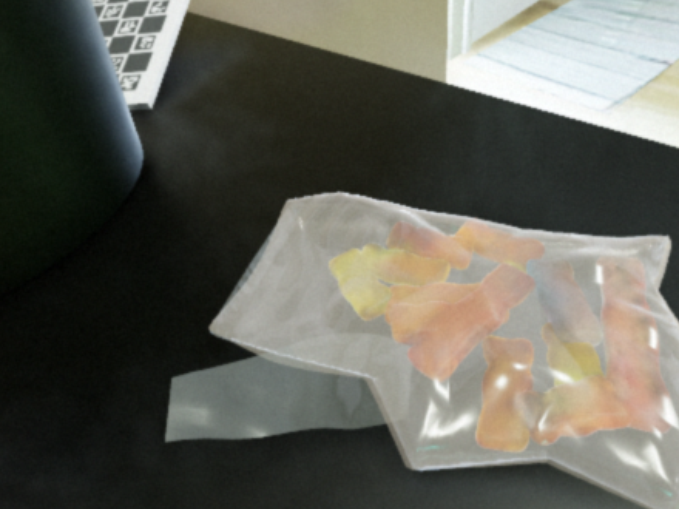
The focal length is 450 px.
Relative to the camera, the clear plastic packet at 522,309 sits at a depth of 5 in.
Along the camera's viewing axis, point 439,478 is 5 in out.
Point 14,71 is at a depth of 6 in.
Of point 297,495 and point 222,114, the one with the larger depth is point 222,114.
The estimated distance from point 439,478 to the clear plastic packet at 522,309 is 2 in.
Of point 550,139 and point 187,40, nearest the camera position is point 550,139.
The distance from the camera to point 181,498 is 5 in.
